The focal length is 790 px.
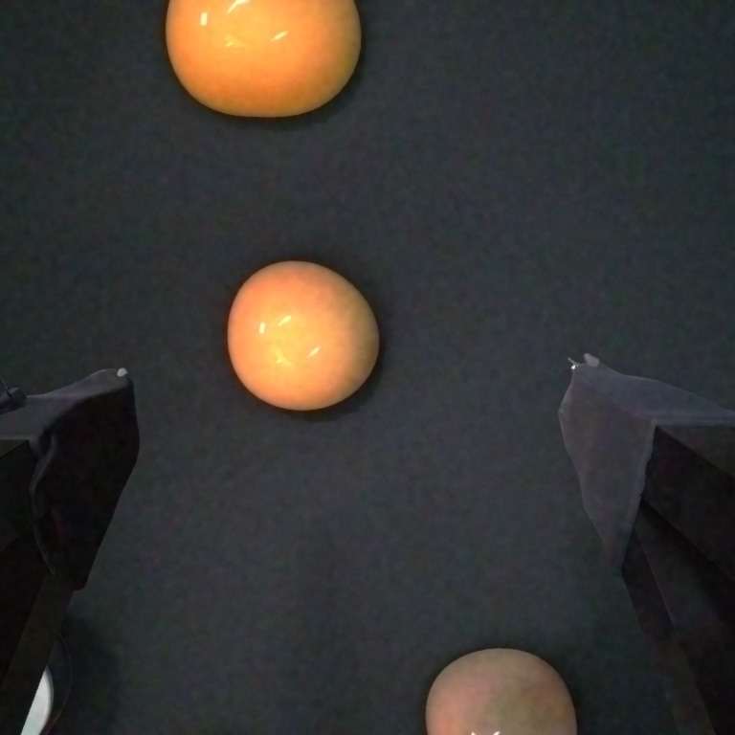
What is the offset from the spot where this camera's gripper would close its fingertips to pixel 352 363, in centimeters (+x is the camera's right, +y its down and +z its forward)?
(-0.1, -0.9, 8.9)

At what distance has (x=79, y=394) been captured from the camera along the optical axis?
10.2cm

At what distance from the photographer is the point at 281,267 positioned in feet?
0.671

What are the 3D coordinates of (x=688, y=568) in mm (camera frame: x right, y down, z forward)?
(38, 24, 92)

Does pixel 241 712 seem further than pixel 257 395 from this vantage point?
Yes

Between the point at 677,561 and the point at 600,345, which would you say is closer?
the point at 677,561

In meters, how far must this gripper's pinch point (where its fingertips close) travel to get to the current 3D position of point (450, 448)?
0.115

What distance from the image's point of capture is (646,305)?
21.8 centimetres

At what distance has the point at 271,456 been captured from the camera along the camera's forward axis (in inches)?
8.70

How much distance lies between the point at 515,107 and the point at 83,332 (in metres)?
0.132

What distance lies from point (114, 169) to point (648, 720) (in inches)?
8.65

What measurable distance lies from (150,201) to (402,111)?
0.072 m

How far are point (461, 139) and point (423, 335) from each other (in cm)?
5.4

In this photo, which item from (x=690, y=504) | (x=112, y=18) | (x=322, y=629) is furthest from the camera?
(x=322, y=629)

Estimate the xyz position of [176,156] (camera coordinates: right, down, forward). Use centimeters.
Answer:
(-5.1, -5.6, 21.0)

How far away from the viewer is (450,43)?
0.208 m

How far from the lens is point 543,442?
0.222 m

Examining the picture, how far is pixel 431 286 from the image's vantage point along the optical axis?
216 millimetres

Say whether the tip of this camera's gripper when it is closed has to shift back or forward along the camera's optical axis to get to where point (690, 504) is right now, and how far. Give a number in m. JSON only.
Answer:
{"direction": "back", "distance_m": 0.029}

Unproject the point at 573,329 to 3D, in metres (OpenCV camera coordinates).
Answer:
(0.057, -0.010, 0.218)

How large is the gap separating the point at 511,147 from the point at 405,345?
6.0cm

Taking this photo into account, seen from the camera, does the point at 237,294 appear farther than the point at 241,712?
No

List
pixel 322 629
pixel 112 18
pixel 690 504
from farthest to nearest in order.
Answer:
pixel 322 629
pixel 112 18
pixel 690 504

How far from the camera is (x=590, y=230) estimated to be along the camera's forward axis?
0.215 metres

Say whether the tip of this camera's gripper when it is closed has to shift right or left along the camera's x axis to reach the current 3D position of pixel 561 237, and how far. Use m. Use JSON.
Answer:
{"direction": "right", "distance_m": 0.056}

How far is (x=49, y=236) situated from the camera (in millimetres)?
212

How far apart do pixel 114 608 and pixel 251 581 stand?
0.040 m
